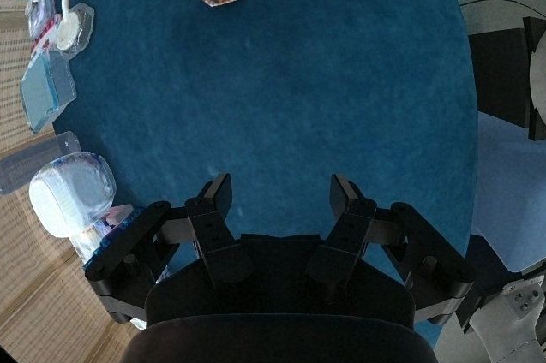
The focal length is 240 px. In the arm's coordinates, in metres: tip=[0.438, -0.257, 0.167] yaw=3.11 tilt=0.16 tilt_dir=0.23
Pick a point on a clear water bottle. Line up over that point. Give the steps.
Clear water bottle: at (23, 163)
Going straight down, the gripper lands at: (297, 137)
Offset right in the picture ≈ -0.386 m
Offset up in the picture ≈ -0.005 m
Picture right, in the arm's axes = (cos(yaw), sin(yaw)) = (cos(3.11), sin(3.11)) = (-1.000, 0.032)
Picture up, in the arm's axes = (-sin(yaw), cos(yaw)) = (-0.032, -1.000)
Move = offset right · picture right + offset up · picture up = -0.386 · (-1.000, 0.032) + (-0.005) · (-0.032, -1.000) = (0.386, -0.007) m
Target = tip + move = (0.438, -0.257) + (0.386, -0.007) = (0.824, -0.264) m
Length of the move = √(0.386² + (-0.007)²) = 0.386 m
Lined up before moving (within 0.02 m)? 0.386 ≥ 0.02, so no
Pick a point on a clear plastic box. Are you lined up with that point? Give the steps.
Clear plastic box: at (62, 80)
Going straight down, the gripper lands at: (297, 137)
Offset right in the picture ≈ -0.369 m
Offset up in the picture ≈ 0.100 m
Picture right, in the arm's axes = (cos(yaw), sin(yaw)) = (cos(3.11), sin(3.11)) = (-1.000, 0.032)
Picture up, in the arm's axes = (-sin(yaw), cos(yaw)) = (-0.032, -1.000)
Move = offset right · picture right + offset up · picture up = -0.369 · (-1.000, 0.032) + 0.100 · (-0.032, -1.000) = (0.366, -0.112) m
Target = tip + move = (0.438, -0.257) + (0.366, -0.112) = (0.804, -0.369) m
Length of the move = √(0.366² + (-0.112)²) = 0.383 m
Lined up (within 0.02 m)? 0.383 ≥ 0.02, so no
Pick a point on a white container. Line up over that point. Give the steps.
White container: at (63, 212)
Going straight down, the gripper lands at: (297, 137)
Offset right in the picture ≈ -0.300 m
Offset up in the picture ≈ -0.074 m
Picture right, in the arm's axes = (cos(yaw), sin(yaw)) = (cos(3.11), sin(3.11)) = (-1.000, 0.032)
Picture up, in the arm's axes = (-sin(yaw), cos(yaw)) = (-0.032, -1.000)
Move = offset right · picture right + offset up · picture up = -0.300 · (-1.000, 0.032) + (-0.074) · (-0.032, -1.000) = (0.302, 0.064) m
Target = tip + move = (0.438, -0.257) + (0.302, 0.064) = (0.740, -0.193) m
Length of the move = √(0.302² + 0.064²) = 0.309 m
Lined up before moving (within 0.02 m)? 0.309 ≥ 0.02, so no
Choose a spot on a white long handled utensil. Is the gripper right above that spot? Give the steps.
White long handled utensil: at (69, 44)
Going straight down, the gripper lands at: (297, 137)
Offset right in the picture ≈ -0.332 m
Offset up in the picture ≈ 0.152 m
Picture right, in the arm's axes = (cos(yaw), sin(yaw)) = (cos(3.11), sin(3.11)) = (-1.000, 0.032)
Picture up, in the arm's axes = (-sin(yaw), cos(yaw)) = (-0.032, -1.000)
Move = offset right · picture right + offset up · picture up = -0.332 · (-1.000, 0.032) + 0.152 · (-0.032, -1.000) = (0.327, -0.163) m
Target = tip + move = (0.438, -0.257) + (0.327, -0.163) = (0.765, -0.420) m
Length of the move = √(0.327² + (-0.163)²) = 0.365 m
Lined up (within 0.02 m)? 0.365 ≥ 0.02, so no
